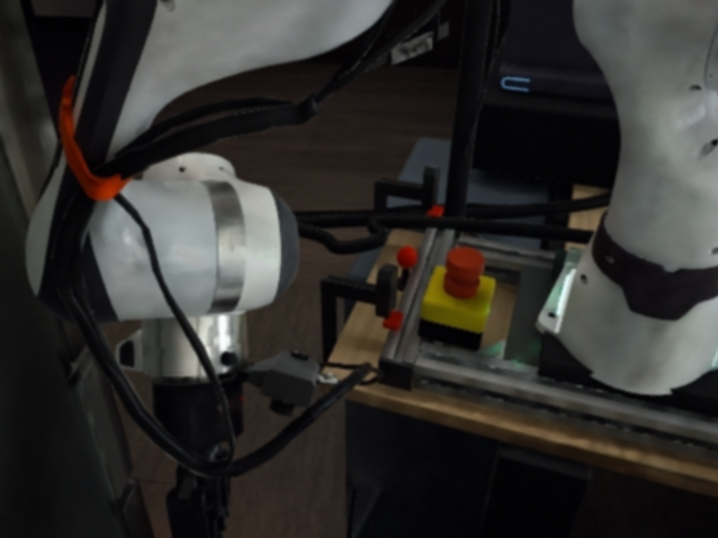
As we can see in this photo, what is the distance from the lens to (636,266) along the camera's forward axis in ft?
1.978

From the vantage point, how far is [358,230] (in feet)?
8.115

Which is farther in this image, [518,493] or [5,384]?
[518,493]

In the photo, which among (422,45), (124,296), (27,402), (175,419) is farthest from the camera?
(27,402)

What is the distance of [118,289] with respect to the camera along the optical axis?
1.356ft

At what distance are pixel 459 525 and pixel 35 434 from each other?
77.4cm

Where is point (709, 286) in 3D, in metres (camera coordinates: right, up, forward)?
(0.301, -0.015, 0.598)

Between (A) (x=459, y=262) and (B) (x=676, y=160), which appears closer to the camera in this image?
(B) (x=676, y=160)

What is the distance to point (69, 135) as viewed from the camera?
35.3 centimetres

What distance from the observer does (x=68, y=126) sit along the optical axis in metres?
0.356

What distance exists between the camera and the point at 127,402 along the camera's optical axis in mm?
391

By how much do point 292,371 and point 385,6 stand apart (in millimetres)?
293

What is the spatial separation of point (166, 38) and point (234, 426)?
13.08 inches

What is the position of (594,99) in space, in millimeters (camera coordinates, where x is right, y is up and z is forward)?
(356, 257, 1041)

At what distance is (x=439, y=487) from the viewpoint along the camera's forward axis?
1.114 meters

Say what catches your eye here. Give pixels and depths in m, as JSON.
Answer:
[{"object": "stop button", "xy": [443, 322], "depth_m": 0.716}]

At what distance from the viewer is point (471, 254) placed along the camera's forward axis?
70.0cm

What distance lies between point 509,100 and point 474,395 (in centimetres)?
51.8
